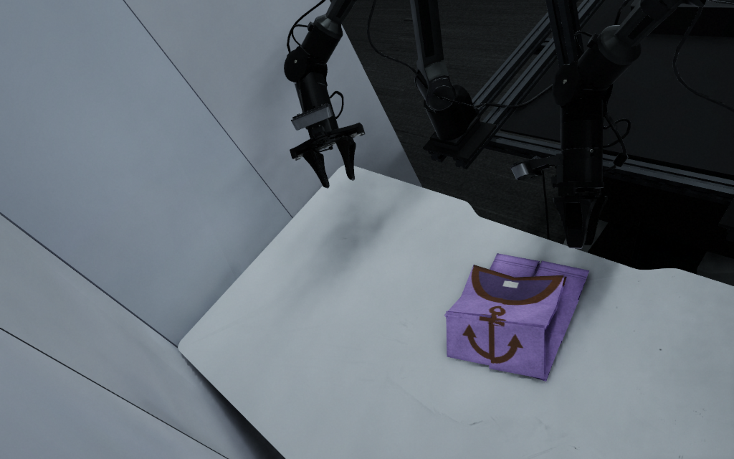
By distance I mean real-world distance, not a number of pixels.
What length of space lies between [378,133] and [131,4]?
2.311ft

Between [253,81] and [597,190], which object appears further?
[253,81]

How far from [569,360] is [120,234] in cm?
84.6

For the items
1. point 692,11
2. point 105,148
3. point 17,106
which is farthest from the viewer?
point 692,11

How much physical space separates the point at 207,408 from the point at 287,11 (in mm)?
842

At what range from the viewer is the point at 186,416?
865mm

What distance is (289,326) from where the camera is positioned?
1094 millimetres

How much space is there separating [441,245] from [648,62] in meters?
0.607

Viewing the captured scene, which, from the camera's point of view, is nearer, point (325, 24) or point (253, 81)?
point (325, 24)

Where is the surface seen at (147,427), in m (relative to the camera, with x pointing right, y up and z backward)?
(-0.261, -0.235, -0.640)

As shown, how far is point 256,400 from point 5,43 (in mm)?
730

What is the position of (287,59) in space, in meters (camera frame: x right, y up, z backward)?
(-0.149, 0.320, -1.011)

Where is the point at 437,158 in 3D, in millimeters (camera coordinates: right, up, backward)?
(161, 161, -1231)

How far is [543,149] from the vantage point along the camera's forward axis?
112.5cm

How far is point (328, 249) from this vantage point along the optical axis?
47.00 inches

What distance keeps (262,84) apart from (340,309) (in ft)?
1.722

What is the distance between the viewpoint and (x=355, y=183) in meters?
1.303

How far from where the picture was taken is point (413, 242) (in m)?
1.100

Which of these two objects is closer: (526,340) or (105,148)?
(526,340)

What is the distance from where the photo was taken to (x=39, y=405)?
0.412m

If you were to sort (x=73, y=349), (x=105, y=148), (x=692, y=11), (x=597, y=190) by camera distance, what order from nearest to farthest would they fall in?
(x=73, y=349) → (x=597, y=190) → (x=105, y=148) → (x=692, y=11)

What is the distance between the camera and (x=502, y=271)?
954 mm

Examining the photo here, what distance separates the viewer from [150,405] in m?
0.773
